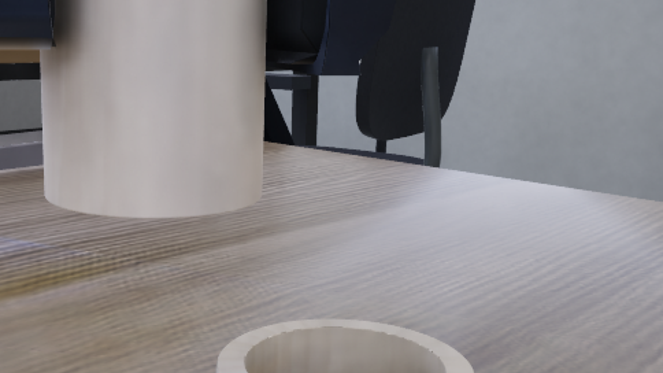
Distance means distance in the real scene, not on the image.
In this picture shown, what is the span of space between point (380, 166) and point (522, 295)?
0.203 meters

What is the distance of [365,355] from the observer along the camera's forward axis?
15.1cm

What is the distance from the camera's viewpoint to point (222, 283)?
22.1 centimetres

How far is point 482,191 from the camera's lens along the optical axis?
1.192 ft

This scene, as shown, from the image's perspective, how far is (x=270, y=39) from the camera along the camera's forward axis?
112mm

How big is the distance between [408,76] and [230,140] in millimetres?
1649

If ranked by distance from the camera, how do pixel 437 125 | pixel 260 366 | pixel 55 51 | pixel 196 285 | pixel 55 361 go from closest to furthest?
pixel 55 51, pixel 260 366, pixel 55 361, pixel 196 285, pixel 437 125

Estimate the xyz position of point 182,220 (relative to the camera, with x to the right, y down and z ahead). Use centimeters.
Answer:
(-5.3, 1.2, 29.0)

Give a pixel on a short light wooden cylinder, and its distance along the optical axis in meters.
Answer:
(123, 91), 0.093 meters

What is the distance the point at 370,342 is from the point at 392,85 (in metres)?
1.541

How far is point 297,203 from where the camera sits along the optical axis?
32.5cm

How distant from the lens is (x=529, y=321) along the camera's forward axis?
0.662 ft

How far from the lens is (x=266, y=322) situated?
0.193 metres

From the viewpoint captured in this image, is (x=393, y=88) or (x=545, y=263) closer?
(x=545, y=263)

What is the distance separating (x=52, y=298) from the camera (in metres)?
0.203

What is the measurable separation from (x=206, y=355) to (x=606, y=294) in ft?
0.372

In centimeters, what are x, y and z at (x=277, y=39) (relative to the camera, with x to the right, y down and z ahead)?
(-0.7, -1.9, 11.0)

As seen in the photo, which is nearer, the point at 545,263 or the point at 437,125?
the point at 545,263
